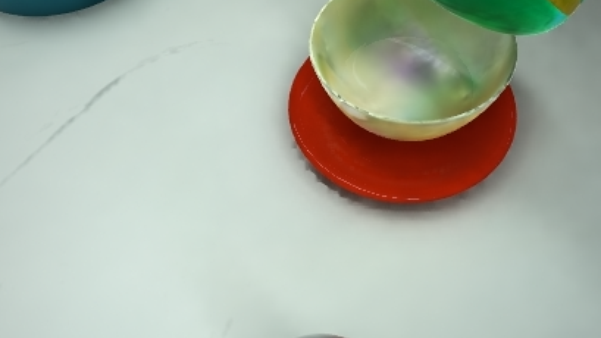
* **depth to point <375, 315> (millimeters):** 237
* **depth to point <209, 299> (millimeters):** 244
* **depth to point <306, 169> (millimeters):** 273
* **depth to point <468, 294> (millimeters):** 239
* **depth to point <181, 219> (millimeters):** 263
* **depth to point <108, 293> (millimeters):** 247
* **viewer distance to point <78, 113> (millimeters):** 296
